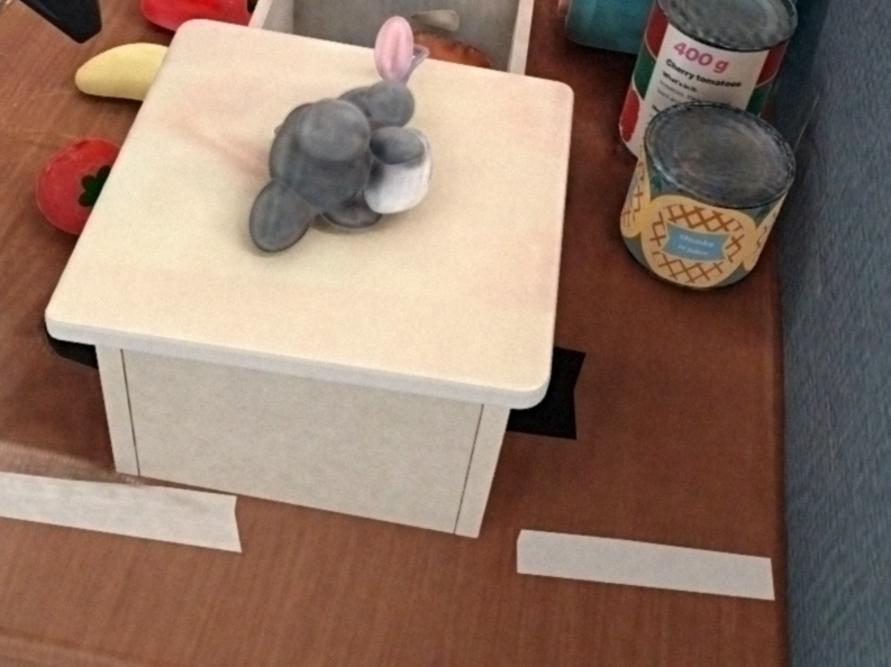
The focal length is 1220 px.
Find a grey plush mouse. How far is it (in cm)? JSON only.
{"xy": [334, 174], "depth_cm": 37.8}
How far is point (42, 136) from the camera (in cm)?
55.8
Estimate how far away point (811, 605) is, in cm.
41.9
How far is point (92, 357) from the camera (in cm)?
47.8
